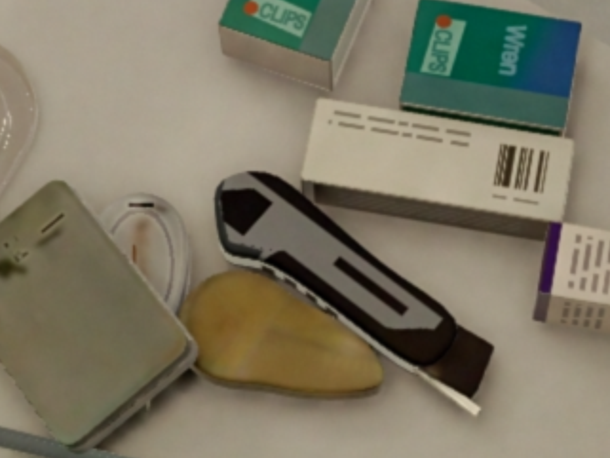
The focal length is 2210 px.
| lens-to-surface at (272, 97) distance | 39.3 inches. |
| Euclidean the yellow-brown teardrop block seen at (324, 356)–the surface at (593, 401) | 4.6 inches. |
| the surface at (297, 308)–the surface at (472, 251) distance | 3.3 inches. |
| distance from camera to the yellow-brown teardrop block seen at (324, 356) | 36.8 inches. |
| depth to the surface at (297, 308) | 37.1 inches. |
